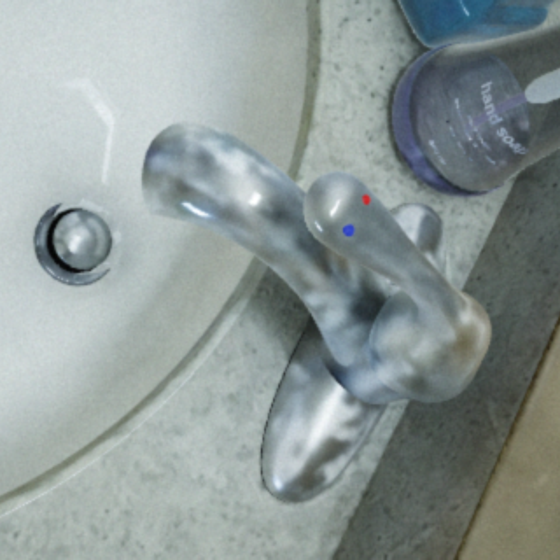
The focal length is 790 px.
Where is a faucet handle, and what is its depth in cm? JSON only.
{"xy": [440, 343], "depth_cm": 28.3}
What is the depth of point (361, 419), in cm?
36.2
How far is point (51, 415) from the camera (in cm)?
43.9
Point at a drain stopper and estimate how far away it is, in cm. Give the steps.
Pixel: (79, 247)
Edge pixels: (83, 210), (83, 269)
Apparent span = 269 − 210 = 59 px
Physical span ≈ 3.6 cm
Distance = focal length × physical span ÷ apparent span = 790 × 3.6 ÷ 59 = 48.2 cm
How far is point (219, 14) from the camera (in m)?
0.482
